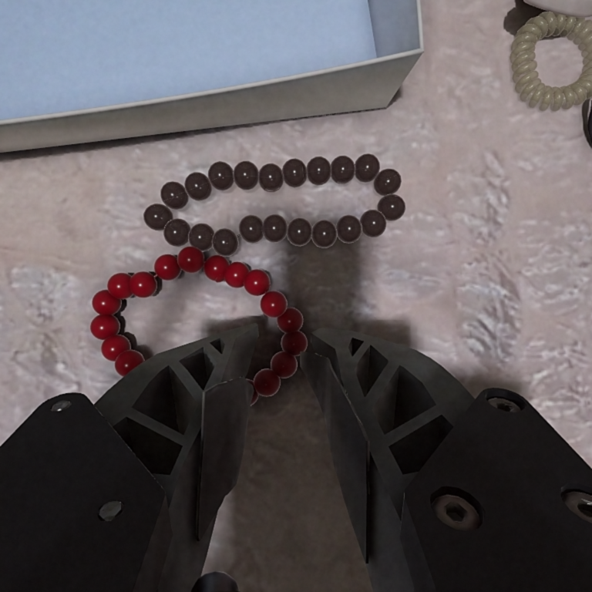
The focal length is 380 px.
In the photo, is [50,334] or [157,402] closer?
[157,402]

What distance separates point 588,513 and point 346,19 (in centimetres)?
17.6

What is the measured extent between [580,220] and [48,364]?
0.211 meters

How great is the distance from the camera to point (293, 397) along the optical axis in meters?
0.143

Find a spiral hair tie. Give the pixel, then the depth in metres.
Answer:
(519, 45), 0.149 metres

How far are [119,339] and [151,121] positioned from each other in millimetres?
77

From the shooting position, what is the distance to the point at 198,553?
0.215ft

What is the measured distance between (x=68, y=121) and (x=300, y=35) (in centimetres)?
9.4

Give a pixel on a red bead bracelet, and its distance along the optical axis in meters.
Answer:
[276, 301], 0.133 meters

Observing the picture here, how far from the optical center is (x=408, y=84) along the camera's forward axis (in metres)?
0.155

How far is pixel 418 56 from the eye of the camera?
12.2cm

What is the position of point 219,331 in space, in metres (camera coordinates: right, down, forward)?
(-0.029, 0.013, 0.145)

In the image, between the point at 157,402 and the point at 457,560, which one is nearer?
the point at 457,560

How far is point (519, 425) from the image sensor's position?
56 mm

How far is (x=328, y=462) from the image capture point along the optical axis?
139 mm

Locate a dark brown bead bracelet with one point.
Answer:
(257,230)

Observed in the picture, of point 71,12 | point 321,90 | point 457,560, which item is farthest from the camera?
point 71,12

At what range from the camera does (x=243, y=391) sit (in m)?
0.097

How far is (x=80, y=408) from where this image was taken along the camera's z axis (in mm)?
58

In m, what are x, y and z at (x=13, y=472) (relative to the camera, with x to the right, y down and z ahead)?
(-0.035, 0.022, 0.047)
